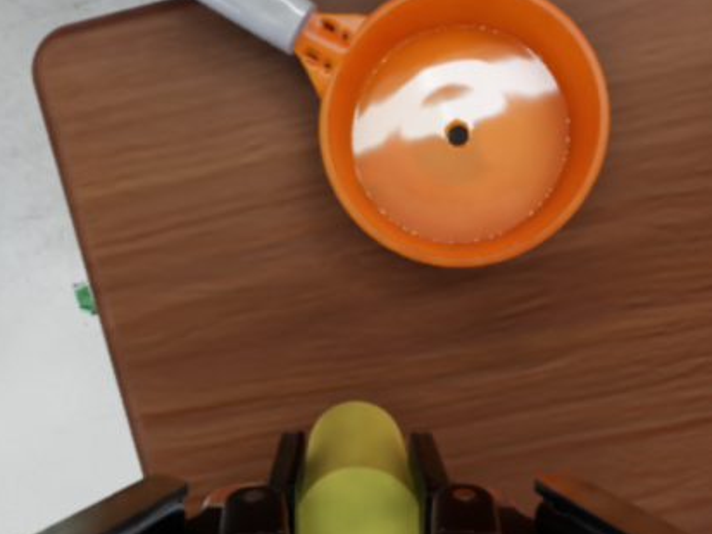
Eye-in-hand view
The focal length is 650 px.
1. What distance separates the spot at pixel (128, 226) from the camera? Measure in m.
0.242 meters.
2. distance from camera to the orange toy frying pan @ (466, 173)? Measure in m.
0.229 meters.
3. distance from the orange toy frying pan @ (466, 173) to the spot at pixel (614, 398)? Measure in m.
0.103 meters.
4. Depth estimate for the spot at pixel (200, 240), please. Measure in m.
0.242 meters.
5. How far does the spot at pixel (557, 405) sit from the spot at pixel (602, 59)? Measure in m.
0.127 meters.
